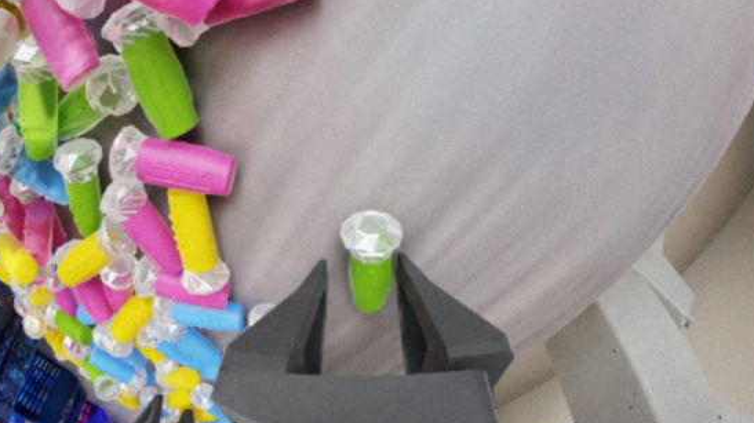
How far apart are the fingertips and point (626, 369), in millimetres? 438
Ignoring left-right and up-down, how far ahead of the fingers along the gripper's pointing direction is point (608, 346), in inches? 3
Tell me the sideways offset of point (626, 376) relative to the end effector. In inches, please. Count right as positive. 14
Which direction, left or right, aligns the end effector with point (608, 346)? right
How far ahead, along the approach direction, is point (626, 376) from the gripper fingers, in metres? 0.01
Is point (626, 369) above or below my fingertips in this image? below
